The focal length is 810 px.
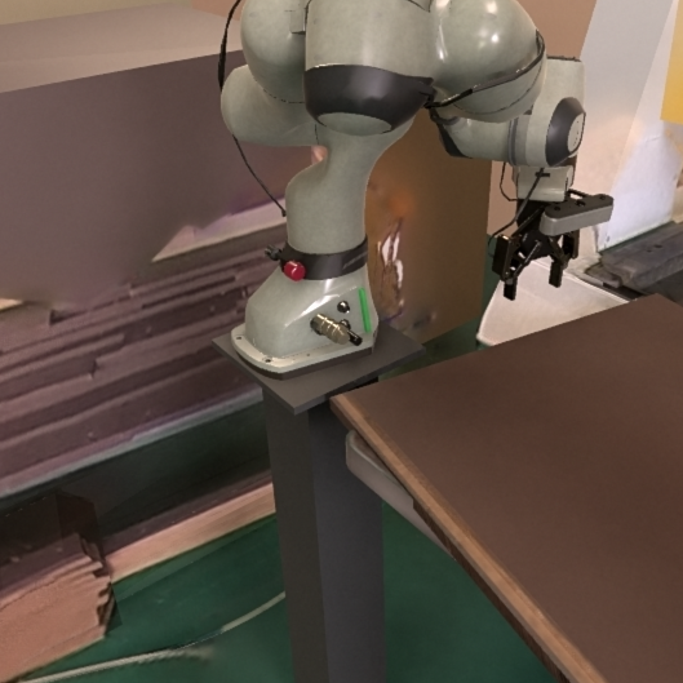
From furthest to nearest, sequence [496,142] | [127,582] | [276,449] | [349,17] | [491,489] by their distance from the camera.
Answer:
1. [127,582]
2. [276,449]
3. [496,142]
4. [491,489]
5. [349,17]

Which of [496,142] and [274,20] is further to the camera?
[496,142]

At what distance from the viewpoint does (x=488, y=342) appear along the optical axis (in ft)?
5.026

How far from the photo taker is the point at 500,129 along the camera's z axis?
3.369ft

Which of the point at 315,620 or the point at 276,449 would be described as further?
the point at 315,620

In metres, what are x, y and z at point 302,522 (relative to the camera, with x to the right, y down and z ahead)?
(-0.063, 0.292, 1.321)

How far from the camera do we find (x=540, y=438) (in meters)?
0.996

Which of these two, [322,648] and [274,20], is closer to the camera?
[274,20]

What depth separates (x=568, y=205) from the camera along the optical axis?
1.109 m

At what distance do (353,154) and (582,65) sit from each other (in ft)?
1.090

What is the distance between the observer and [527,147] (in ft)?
3.356

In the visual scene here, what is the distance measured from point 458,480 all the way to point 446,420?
115 millimetres

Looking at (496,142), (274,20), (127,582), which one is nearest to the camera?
(274,20)

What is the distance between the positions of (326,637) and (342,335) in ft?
2.018

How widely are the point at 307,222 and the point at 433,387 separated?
0.280 meters

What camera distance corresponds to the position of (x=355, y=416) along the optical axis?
3.442 ft

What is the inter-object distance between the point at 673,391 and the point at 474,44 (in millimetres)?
577

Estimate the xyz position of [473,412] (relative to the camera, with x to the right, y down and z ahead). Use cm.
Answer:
(16.9, 9.1, 104.6)

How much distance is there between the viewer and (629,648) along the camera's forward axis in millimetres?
739

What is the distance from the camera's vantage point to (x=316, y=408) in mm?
1172

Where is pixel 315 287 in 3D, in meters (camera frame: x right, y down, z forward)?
(-0.036, -0.075, 1.123)

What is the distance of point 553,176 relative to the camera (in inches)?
43.51

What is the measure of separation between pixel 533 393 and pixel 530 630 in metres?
0.383
